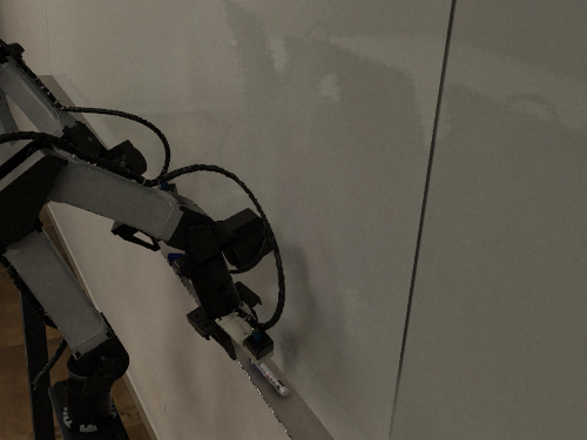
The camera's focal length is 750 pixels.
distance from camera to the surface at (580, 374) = 63.5 cm
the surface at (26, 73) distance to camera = 142.3 cm
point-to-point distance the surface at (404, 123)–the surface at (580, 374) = 32.4 cm
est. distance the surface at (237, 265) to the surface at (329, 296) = 14.5 cm
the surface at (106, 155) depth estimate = 142.4 cm
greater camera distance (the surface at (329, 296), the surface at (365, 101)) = the surface at (329, 296)
